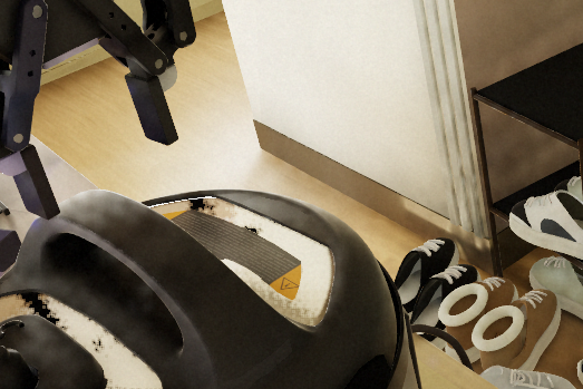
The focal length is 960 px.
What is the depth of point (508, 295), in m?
1.998
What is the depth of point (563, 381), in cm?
175.5
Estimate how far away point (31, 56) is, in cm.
41.7
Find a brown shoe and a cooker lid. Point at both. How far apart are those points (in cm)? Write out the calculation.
Brown shoe: at (534, 330), depth ≈ 186.9 cm
Cooker lid: at (224, 288), depth ≈ 45.0 cm
Gap in the image plane ≈ 51.9 cm
Depth gap = 186.9 − 45.0 = 141.9 cm
Distance = √(gap in the image plane² + depth gap²) = √(51.9² + 141.9²) = 151.1 cm
